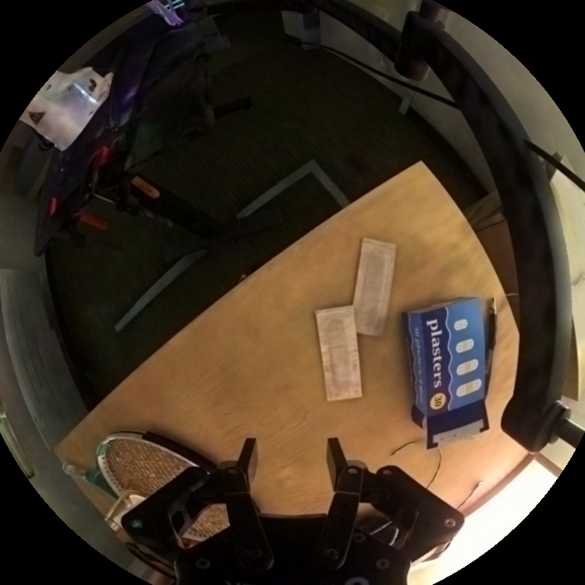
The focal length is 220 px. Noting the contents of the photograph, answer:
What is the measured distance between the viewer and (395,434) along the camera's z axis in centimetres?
20.1

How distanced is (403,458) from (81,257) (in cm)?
205.3

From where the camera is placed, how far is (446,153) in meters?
0.876

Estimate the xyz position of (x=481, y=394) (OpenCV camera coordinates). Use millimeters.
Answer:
(187, 101, 149)

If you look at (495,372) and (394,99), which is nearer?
(495,372)

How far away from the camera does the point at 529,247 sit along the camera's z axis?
50 mm

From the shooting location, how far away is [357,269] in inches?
8.19

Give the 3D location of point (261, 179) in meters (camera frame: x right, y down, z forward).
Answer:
(-0.153, -0.561, 1.004)

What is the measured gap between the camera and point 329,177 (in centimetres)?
96.9

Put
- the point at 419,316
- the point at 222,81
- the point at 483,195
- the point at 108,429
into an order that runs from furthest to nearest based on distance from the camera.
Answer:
the point at 222,81, the point at 483,195, the point at 108,429, the point at 419,316

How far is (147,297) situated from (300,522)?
1.300 metres

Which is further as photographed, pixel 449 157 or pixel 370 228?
pixel 449 157

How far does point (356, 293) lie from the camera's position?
20.6cm

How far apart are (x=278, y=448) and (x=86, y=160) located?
59.2cm

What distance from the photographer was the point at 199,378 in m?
0.225

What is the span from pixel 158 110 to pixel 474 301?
1.690ft

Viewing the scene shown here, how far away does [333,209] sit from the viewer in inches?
38.07
